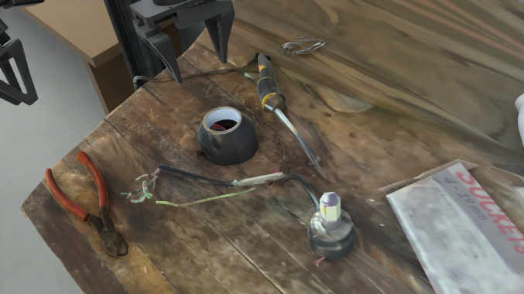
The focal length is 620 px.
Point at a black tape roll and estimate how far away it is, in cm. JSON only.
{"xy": [238, 146], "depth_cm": 81.7}
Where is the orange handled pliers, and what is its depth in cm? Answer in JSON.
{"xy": [114, 237], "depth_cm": 76.2}
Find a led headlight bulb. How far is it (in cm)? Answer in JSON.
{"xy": [329, 215], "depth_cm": 69.2}
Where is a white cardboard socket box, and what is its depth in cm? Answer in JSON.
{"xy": [464, 229], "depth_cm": 71.9}
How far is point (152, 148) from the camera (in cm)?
86.7
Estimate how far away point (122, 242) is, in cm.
76.0
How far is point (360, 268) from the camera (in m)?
0.717
